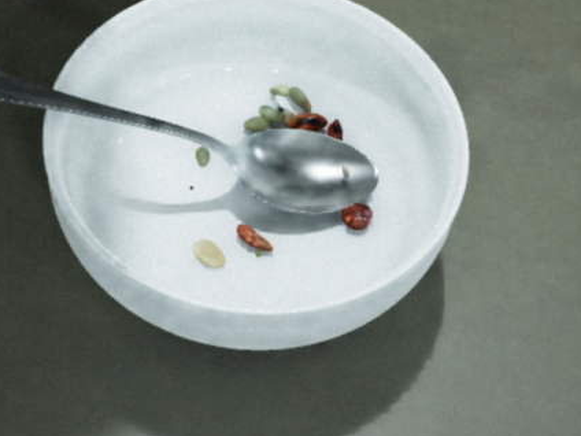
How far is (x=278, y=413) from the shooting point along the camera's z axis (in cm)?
44.7

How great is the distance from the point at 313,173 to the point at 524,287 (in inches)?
4.04

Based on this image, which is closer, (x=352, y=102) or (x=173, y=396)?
(x=173, y=396)

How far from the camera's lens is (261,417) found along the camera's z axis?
1.460 feet

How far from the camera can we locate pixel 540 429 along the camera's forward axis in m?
0.452

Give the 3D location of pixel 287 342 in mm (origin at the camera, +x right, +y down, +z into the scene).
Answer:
(-1, 44, 410)

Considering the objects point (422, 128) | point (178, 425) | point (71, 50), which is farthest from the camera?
point (71, 50)

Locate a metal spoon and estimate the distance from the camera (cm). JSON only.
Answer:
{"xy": [317, 185], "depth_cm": 48.8}

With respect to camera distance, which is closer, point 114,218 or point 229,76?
point 114,218

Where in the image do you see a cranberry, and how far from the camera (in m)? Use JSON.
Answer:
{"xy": [352, 217], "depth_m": 0.476}

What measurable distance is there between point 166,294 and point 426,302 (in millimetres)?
135

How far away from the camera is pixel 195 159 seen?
1.627 feet

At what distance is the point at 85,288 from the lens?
47.1cm

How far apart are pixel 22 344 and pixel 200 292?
7.4 centimetres

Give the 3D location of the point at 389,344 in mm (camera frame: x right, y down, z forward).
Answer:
(41, 52, 468)

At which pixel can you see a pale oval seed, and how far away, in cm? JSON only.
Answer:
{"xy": [202, 250], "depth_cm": 46.8}

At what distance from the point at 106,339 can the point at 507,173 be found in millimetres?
198

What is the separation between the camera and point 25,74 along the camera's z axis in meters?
0.533

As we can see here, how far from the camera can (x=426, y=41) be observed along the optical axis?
56.8 cm

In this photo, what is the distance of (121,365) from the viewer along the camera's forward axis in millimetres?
453
